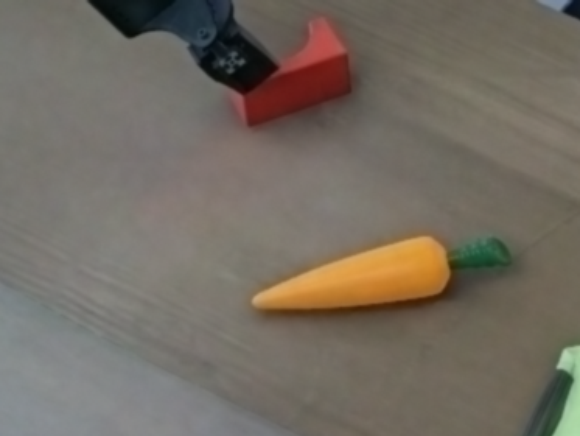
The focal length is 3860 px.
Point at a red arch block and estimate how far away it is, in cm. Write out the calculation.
Location: (327, 75)
Opposite edges: (238, 109), (345, 48)
Span in the image = √((345 − 238)² + (109 − 48)²) = 123 px
Actual span ≈ 6.4 cm
Depth = focal length × actual span / span in the image = 3860 × 6.4 / 123 = 200.8 cm
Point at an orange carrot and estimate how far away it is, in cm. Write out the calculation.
Location: (373, 285)
Opposite edges: (251, 301), (508, 249)
Span in the image = √((508 − 251)² + (301 − 249)²) = 262 px
Actual span ≈ 12.9 cm
Depth = focal length × actual span / span in the image = 3860 × 12.9 / 262 = 190.1 cm
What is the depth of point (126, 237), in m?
1.946
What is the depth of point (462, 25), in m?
2.035
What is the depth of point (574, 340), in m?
1.903
